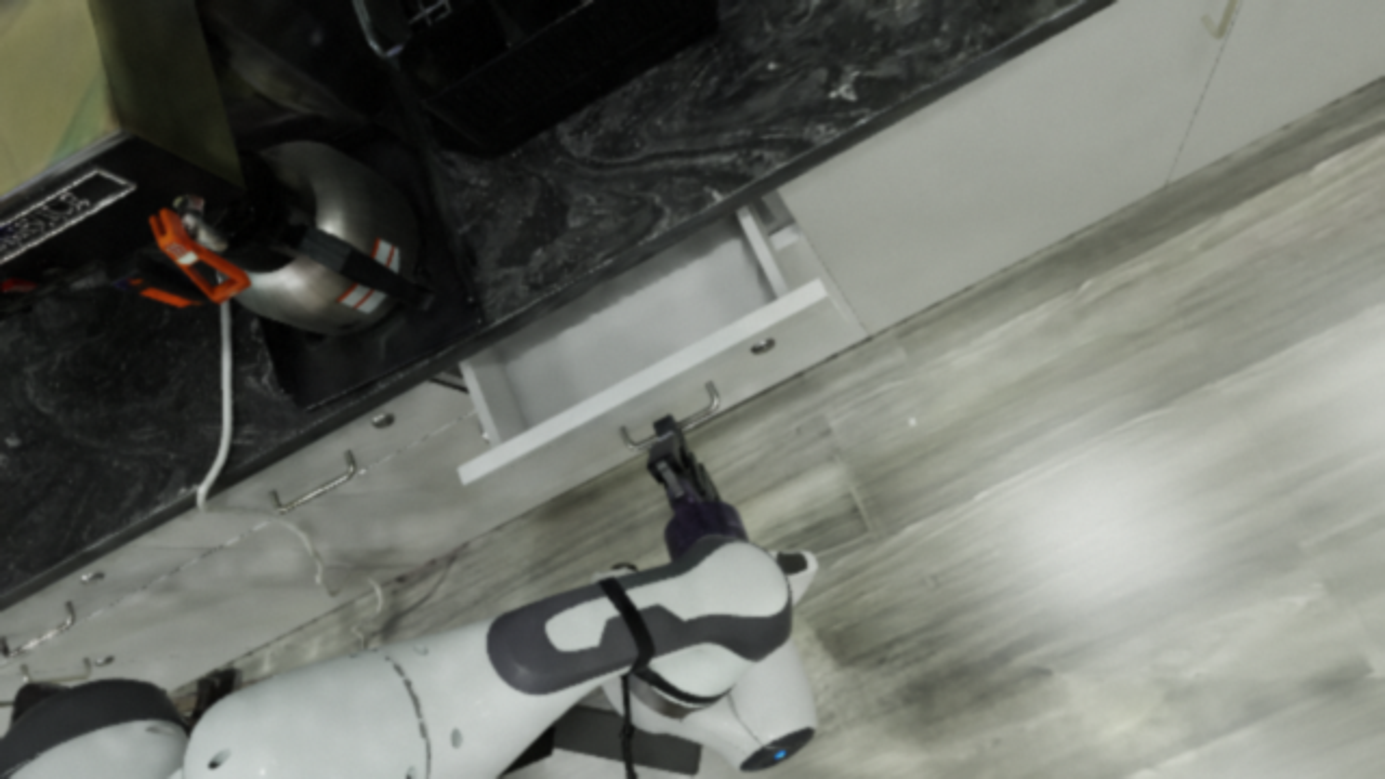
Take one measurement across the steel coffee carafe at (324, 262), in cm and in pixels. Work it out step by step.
Real span ≈ 15.8 cm
Endpoints: (306, 328), (353, 160)
Span in the image = sqrt((353 - 306)^2 + (328 - 160)^2) = 174 px
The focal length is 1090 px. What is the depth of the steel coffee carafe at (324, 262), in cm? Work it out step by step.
Distance from the camera = focal length * real span / span in the image = 1090 * 15.8 / 174 = 99.0 cm
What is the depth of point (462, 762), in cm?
65.2
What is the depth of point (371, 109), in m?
1.033
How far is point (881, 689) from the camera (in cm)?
166.3
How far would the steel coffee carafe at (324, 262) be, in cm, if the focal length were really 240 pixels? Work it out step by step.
Distance from the camera = focal length * real span / span in the image = 240 * 15.8 / 174 = 21.8 cm
